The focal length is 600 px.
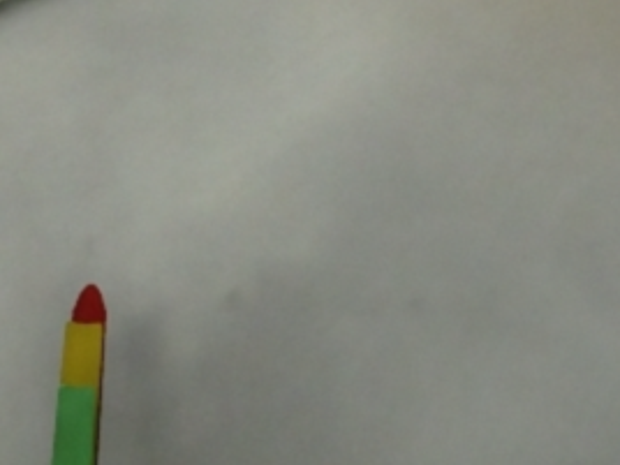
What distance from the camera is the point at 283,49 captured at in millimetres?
191

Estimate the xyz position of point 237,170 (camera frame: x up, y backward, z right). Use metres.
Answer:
(0.017, -0.166, -0.022)

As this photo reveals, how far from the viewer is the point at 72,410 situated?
93 millimetres

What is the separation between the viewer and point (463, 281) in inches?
6.48

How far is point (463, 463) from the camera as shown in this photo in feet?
0.468

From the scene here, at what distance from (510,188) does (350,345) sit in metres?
0.067

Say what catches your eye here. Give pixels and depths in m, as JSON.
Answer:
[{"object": "red spoon", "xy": [91, 304], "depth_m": 0.109}, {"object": "green spoon", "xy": [68, 447], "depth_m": 0.090}, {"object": "yellow spoon", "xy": [86, 359], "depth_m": 0.101}]

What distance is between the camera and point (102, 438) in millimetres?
125

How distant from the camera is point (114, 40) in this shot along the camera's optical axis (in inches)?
7.04

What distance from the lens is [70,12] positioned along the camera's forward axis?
181 millimetres

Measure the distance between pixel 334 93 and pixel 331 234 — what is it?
0.048 meters

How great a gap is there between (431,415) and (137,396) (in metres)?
0.066

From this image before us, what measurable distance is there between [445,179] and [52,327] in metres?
0.113

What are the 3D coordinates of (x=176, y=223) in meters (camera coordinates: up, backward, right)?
(0.002, -0.154, -0.036)

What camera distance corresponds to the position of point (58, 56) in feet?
0.562
